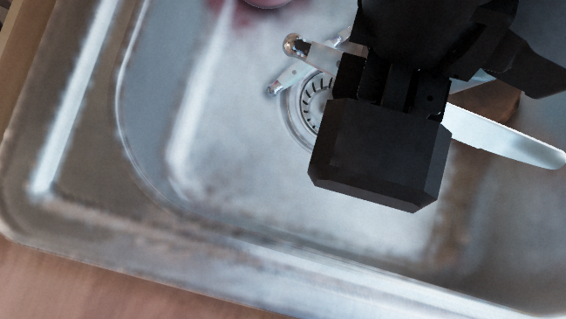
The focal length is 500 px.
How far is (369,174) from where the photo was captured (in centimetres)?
22.7

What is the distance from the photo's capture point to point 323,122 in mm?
241

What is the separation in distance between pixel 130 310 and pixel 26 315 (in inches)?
2.26

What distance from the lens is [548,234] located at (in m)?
0.454

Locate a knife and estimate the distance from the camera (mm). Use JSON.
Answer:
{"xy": [514, 149], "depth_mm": 358}

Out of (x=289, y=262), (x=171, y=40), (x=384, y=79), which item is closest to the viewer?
(x=384, y=79)

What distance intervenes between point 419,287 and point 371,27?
18.5 cm

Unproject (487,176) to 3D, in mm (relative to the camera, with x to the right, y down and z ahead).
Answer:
(224, 18, 554)

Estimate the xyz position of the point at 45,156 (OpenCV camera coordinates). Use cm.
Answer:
(-13.7, -0.2, 29.0)

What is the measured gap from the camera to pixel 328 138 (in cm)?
23.5

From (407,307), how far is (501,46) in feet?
0.599

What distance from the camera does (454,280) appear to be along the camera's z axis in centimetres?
51.7

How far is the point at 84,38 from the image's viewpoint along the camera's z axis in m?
0.306

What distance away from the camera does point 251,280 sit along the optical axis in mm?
305

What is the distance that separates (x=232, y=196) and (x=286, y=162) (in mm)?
70

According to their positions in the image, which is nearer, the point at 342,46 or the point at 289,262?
the point at 289,262

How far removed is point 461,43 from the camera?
0.228 meters
